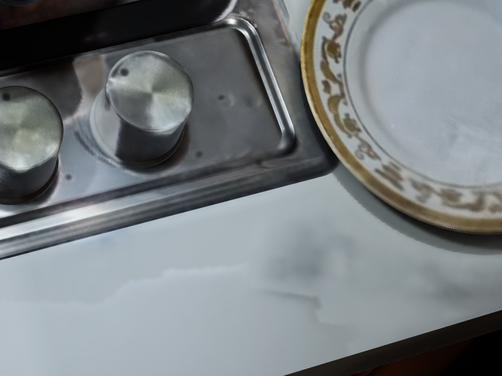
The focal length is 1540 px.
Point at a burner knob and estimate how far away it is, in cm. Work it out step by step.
Location: (3, 167)
Edge pixels: (0, 204), (22, 86)
Size in pixels = √((22 − 0)² + (204 − 86)²) = 120 px
Physical size ≈ 5.2 cm
Distance from the camera = focal length × physical size ÷ size in pixels = 1540 × 5.2 ÷ 120 = 66.7 cm
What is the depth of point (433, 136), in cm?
71.1
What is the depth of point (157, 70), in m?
0.654
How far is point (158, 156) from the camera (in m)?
0.672
